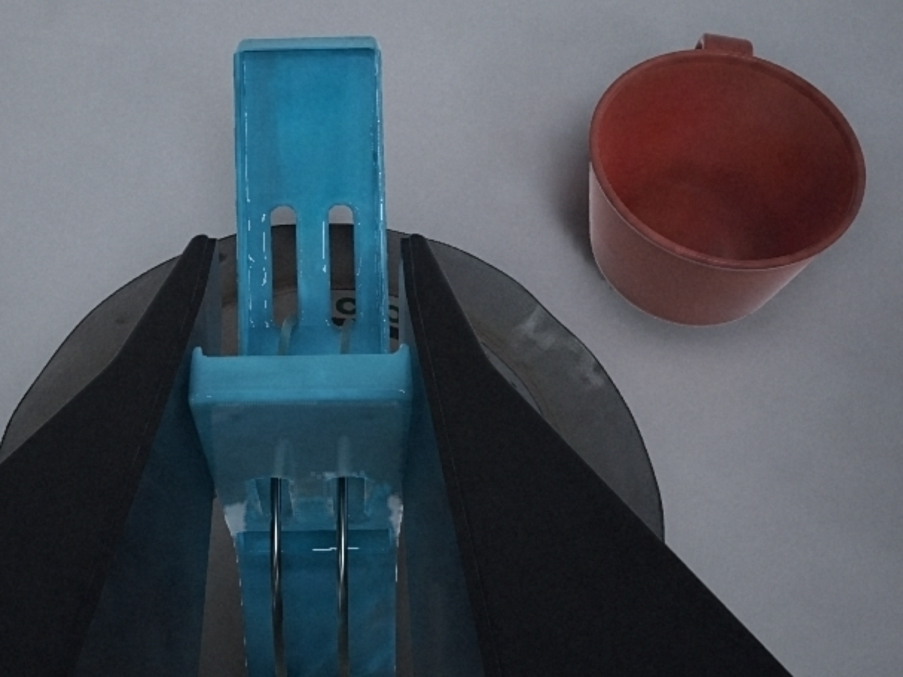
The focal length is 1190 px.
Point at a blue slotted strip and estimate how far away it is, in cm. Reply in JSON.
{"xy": [305, 545], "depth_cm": 16.4}
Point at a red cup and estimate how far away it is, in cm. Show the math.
Pixel: (738, 173)
Opposite edges: (601, 269), (812, 84)
Span in the image = √((812 − 601)² + (269 − 84)²) = 281 px
Real span ≈ 6.2 cm
Depth = focal length × real span / span in the image = 1190 × 6.2 / 281 = 26.3 cm
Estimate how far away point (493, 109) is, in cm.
31.5
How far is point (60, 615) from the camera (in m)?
0.08
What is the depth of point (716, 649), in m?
0.08
